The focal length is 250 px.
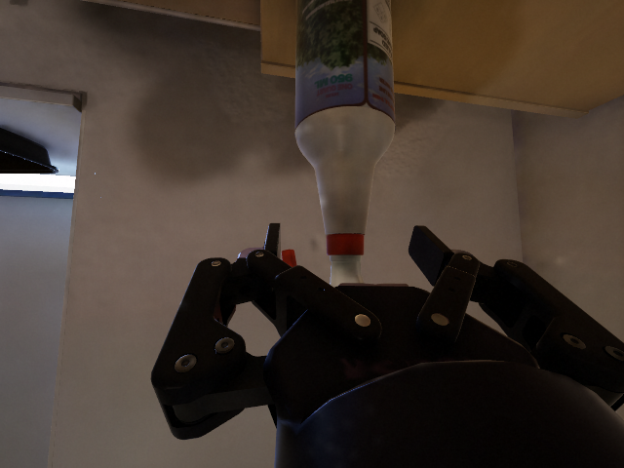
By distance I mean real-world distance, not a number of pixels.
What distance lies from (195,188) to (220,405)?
1.200ft

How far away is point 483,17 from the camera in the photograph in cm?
25.6

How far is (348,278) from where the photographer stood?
19.5cm

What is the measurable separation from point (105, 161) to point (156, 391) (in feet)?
1.370

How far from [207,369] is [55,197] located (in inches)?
33.64

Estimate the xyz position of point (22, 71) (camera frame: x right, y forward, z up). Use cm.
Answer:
(-40.3, 34.3, 22.6)

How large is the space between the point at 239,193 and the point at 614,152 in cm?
58.7

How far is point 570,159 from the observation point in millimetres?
434

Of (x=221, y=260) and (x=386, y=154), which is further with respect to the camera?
(x=386, y=154)

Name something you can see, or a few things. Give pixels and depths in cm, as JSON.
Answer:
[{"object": "black container", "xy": [22, 152], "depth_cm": 41.4}, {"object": "spray bottle", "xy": [353, 79], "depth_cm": 17.7}]

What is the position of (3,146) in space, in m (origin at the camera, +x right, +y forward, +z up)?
(-0.486, 0.388, 0.138)

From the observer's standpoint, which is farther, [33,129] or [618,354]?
[33,129]

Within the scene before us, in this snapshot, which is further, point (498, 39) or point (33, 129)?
point (33, 129)

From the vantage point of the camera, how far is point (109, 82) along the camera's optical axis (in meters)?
0.366

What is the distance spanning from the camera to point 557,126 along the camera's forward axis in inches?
17.90

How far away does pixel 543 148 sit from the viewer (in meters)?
0.475

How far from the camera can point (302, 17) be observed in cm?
20.4

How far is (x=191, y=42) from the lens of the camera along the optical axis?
0.399 metres
